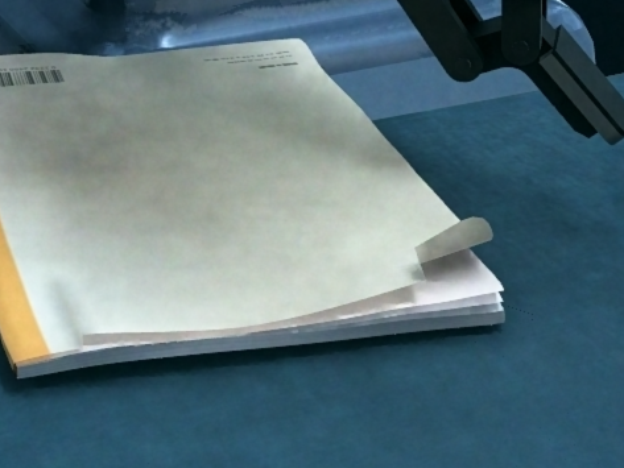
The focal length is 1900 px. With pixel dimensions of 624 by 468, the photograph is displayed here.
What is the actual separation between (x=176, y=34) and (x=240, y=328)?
32.7 centimetres

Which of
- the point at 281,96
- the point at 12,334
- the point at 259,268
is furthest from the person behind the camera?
the point at 281,96

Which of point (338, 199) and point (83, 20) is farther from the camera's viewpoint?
point (83, 20)

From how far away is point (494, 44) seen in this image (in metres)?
0.59

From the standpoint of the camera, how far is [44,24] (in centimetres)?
87.4

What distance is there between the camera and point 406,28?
877 millimetres

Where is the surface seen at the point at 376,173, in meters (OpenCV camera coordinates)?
(0.021, -0.020, 0.624)

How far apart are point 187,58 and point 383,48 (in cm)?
18.3

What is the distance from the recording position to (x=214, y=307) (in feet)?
1.78

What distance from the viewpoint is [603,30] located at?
3.351ft

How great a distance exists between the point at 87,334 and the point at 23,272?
0.05 metres

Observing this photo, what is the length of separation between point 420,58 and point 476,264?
322mm

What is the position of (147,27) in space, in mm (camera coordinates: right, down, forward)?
(-73, -91, 837)

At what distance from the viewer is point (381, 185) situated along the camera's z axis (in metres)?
0.62

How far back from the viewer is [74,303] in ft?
1.78

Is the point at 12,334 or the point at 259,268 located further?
the point at 259,268

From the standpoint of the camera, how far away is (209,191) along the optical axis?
613 mm

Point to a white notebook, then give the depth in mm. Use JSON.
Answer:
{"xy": [355, 243], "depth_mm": 581}
